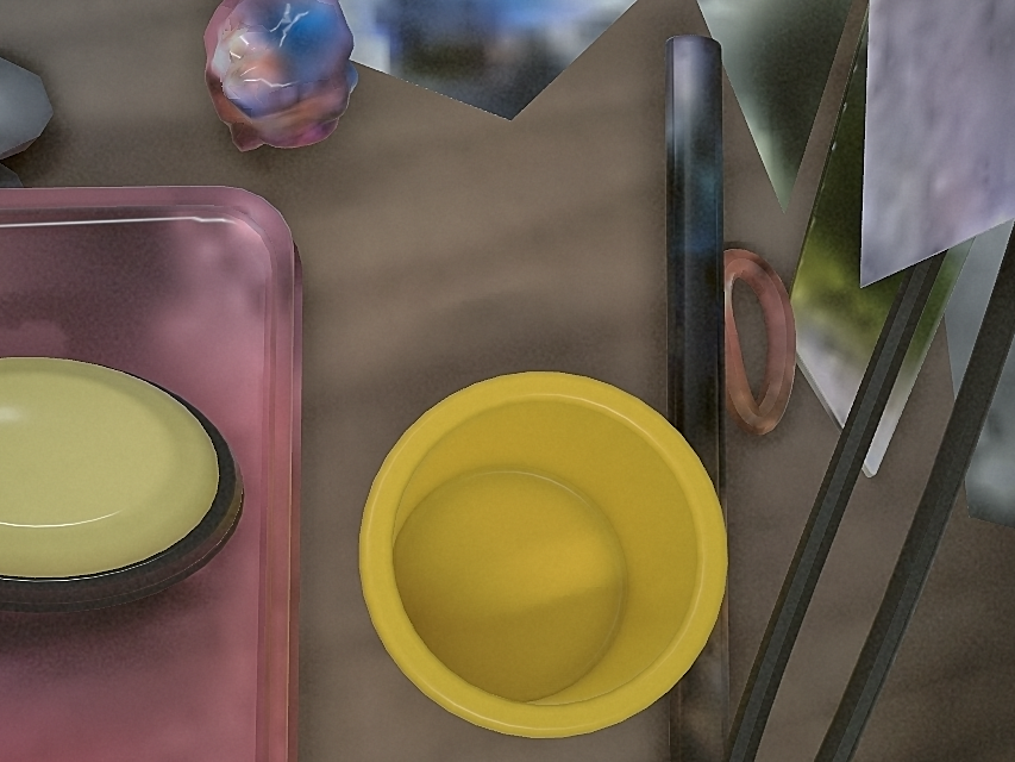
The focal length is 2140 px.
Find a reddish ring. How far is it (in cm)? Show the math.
Position in the image: (740, 399)
Edges: (759, 257), (761, 434)
Size in the image = sqrt((761 - 759)^2 + (434 - 257)^2) = 177 px
Actual size ≈ 4.7 cm
Distance from the camera = focal length * actual size / size in the image = 2140 * 4.7 / 177 = 56.8 cm
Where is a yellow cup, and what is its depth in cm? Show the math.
Position in the image: (564, 626)
Edges: (412, 424), (673, 685)
Size in the image = sqrt((673 - 412)^2 + (685 - 424)^2) = 369 px
Actual size ≈ 8.3 cm
Distance from the camera = focal length * actual size / size in the image = 2140 * 8.3 / 369 = 48.1 cm
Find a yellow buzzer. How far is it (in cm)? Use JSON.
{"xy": [7, 516], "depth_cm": 41.7}
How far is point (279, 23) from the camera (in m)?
0.52
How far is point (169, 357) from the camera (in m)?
0.47
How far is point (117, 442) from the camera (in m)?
0.42
